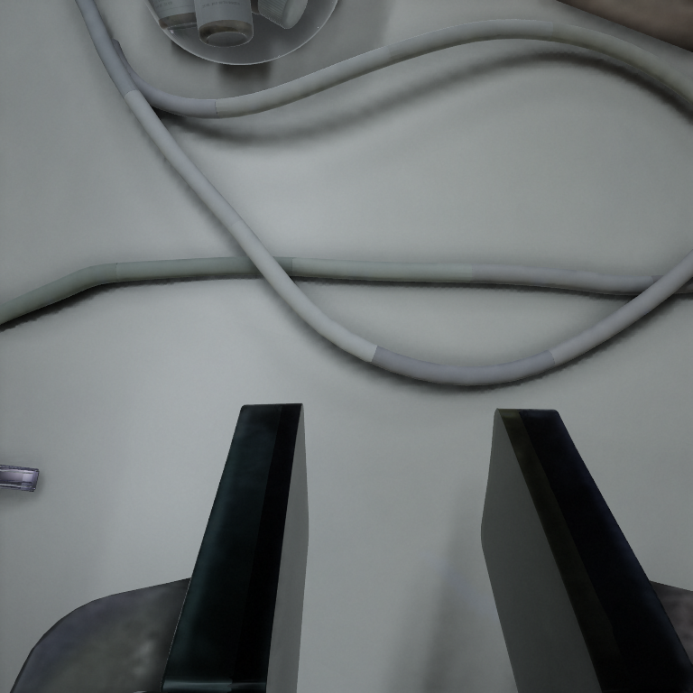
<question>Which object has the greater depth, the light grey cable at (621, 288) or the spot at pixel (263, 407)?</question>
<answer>The light grey cable at (621, 288).</answer>
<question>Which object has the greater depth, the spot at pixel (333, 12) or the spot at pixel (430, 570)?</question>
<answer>The spot at pixel (333, 12).</answer>
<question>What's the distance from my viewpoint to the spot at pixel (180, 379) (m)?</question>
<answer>Approximately 0.272m.</answer>
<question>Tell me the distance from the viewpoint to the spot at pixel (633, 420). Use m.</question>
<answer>Approximately 0.267m.</answer>
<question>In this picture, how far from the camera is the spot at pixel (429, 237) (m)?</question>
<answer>Approximately 0.284m.</answer>
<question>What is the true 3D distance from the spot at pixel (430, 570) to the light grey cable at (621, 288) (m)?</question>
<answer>Approximately 0.140m.</answer>
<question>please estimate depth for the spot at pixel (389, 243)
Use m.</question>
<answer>Approximately 0.284m.</answer>
